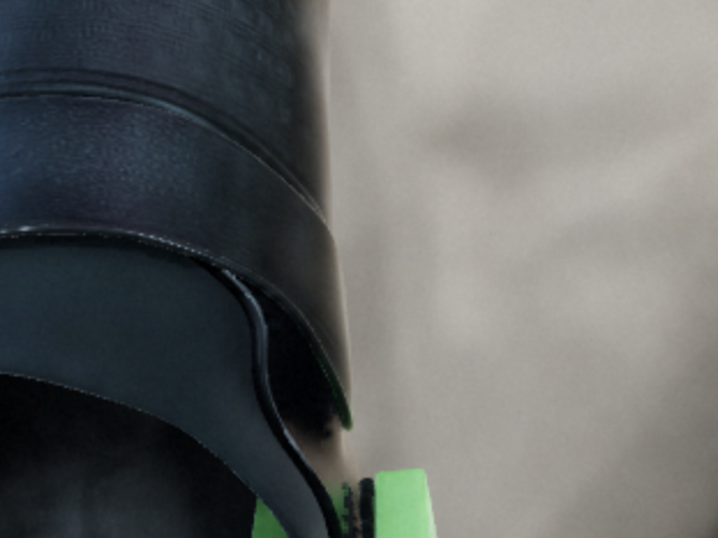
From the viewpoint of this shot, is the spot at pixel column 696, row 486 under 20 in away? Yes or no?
Yes.
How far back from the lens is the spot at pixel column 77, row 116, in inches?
Approximately 4.8 in.
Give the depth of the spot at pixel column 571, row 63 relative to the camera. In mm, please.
Approximately 251 mm.
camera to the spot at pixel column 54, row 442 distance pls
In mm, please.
Approximately 185 mm.
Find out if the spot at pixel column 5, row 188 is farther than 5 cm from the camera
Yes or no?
Yes.
